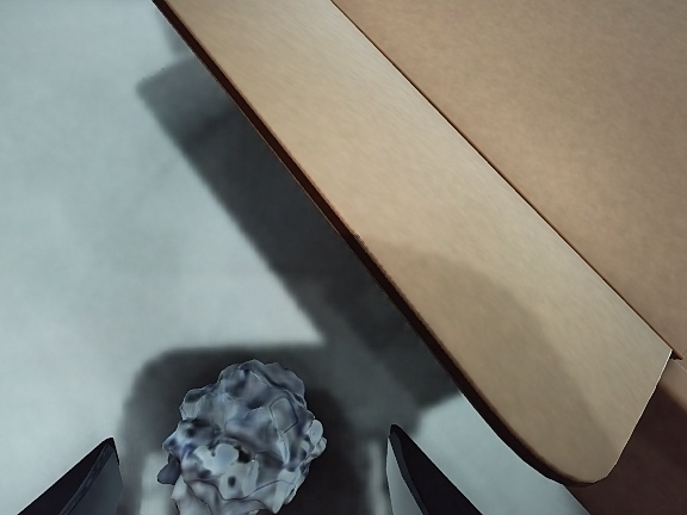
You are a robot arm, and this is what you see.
The spot at x=580, y=146 is how far from the camera? Roughly is fine.
=> about 3 inches
The spot at x=686, y=68 is how far from the camera? Roughly is fine.
=> about 4 inches
The spot at x=204, y=317 is how far from the camera? Roughly is fine.
=> about 5 inches
